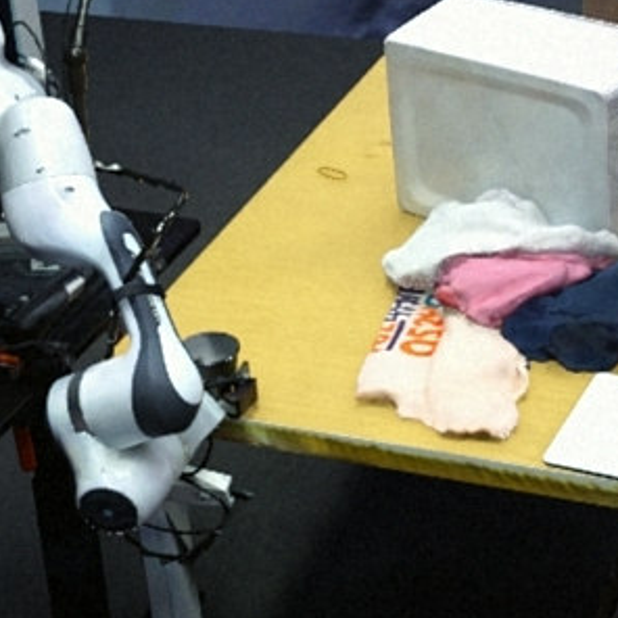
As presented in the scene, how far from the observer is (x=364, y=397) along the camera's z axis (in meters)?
2.287

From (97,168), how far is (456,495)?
130.3cm

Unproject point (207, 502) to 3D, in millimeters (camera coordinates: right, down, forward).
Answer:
(-120, 229, 2246)

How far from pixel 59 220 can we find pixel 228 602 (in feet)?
4.002

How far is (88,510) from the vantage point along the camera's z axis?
206.7cm

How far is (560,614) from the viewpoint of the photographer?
3.062 m

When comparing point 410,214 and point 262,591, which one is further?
point 262,591

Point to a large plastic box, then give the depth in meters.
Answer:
(583, 140), 2.448 meters

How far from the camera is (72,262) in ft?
6.902

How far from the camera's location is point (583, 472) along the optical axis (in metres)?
2.130

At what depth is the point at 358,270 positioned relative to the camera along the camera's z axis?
8.480 ft

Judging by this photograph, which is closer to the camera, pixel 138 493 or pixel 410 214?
pixel 138 493

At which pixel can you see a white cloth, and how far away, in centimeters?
(516, 220), 249.1 centimeters

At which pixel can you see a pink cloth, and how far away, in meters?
(477, 280), 2.410 meters

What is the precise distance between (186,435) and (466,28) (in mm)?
759

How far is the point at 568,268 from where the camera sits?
7.983 ft

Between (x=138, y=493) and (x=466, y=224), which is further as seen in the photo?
(x=466, y=224)

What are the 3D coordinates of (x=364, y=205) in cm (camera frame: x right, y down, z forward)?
(8.1, -15.1, 275.5)

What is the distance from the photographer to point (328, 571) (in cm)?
320.5

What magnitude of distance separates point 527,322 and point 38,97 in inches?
26.26
